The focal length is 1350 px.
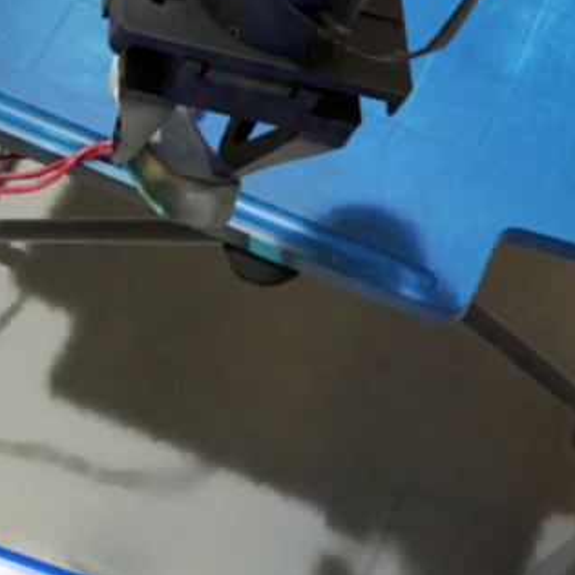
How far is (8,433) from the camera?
3.923 ft

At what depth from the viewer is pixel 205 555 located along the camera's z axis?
116.3 cm

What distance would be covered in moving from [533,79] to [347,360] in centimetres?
48.0

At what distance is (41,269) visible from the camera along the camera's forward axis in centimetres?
125.4

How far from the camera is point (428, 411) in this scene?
3.989 ft

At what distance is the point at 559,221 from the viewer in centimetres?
77.0

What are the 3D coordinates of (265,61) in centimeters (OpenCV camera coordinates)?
(-0.7, -7.2, 42.6)

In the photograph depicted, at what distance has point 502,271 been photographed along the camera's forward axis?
49.98 inches

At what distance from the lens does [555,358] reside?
1.239m

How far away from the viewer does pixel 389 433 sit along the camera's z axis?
1.207m

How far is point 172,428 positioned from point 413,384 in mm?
218

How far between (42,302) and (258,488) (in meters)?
0.259

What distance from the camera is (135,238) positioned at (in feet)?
3.393

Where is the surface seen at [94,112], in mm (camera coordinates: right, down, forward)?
(-111, -101, 785)

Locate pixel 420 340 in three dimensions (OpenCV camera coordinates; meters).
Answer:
(0.122, 0.049, 1.241)
